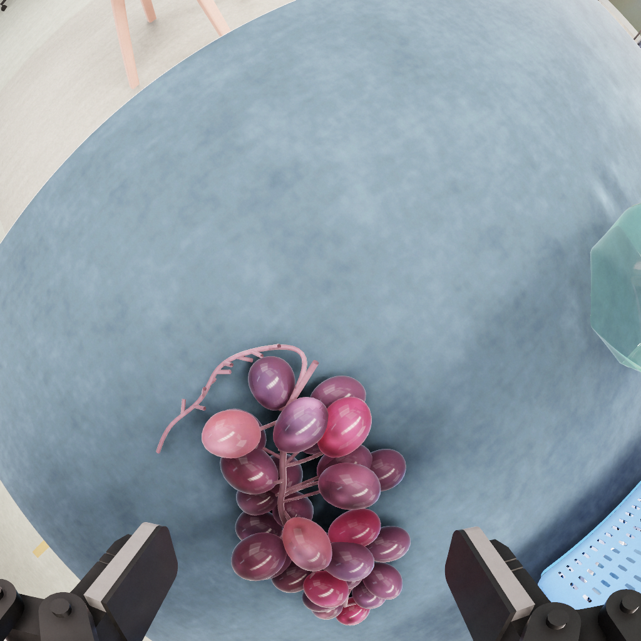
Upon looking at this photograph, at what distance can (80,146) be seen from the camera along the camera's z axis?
0.133m

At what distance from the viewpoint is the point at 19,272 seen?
0.135 m

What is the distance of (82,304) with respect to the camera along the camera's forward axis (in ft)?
0.447

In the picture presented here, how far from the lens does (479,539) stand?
68 millimetres

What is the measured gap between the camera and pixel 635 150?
0.135 metres

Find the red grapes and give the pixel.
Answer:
[288,561]

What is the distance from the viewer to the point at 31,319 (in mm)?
136

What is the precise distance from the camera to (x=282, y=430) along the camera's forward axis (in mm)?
109

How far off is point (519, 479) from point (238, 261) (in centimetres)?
18.3

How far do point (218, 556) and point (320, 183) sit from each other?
198 millimetres

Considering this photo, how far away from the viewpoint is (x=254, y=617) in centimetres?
14.3

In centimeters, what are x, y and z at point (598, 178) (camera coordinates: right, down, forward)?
(17.0, -8.7, 13.6)

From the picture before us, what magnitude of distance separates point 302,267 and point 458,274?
0.069 m

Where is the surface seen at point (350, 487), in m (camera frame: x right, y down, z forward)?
(0.011, 0.058, 0.103)

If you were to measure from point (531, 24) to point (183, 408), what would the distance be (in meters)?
0.334
